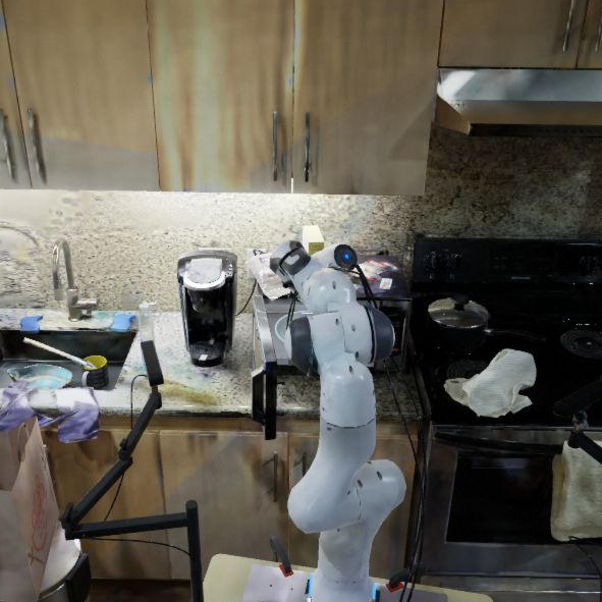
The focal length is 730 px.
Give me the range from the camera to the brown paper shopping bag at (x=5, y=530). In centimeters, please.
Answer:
172
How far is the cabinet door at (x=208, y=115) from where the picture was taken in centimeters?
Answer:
209
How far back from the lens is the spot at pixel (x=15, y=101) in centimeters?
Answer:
207
